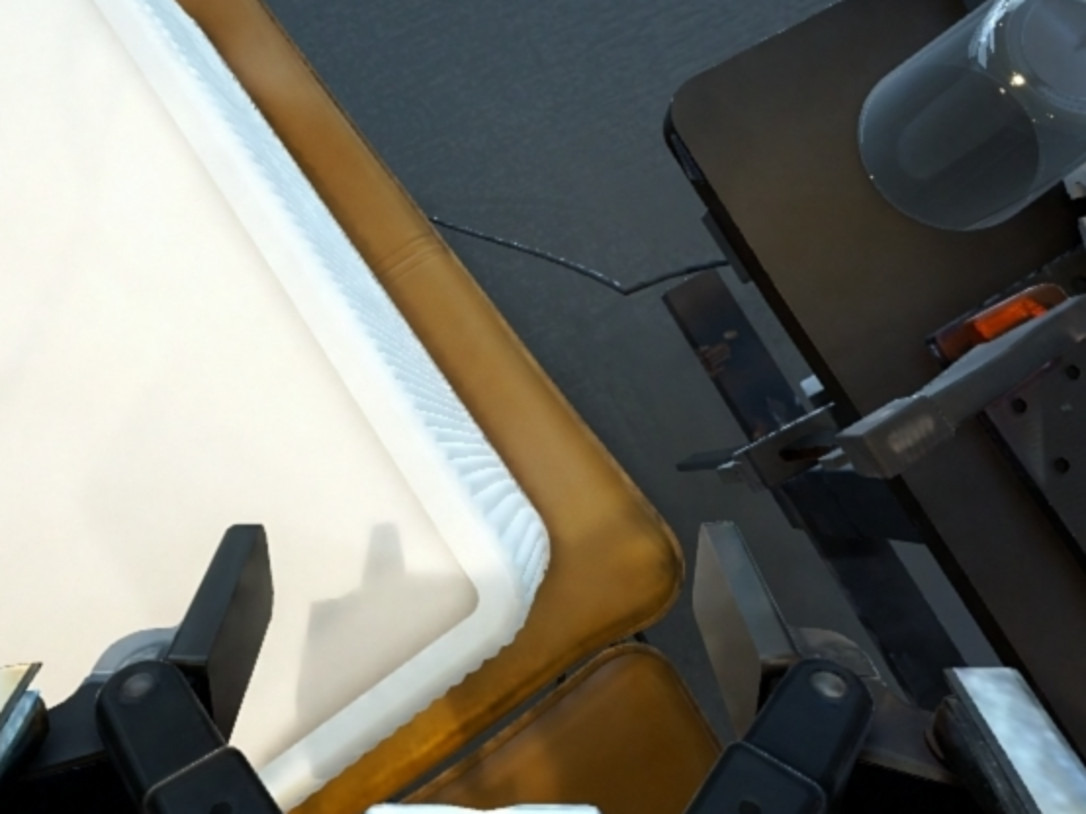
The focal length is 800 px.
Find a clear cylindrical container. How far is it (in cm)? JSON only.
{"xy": [991, 116], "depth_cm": 26.7}
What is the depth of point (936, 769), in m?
0.108
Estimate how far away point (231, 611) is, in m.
0.136
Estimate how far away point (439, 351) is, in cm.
43.4
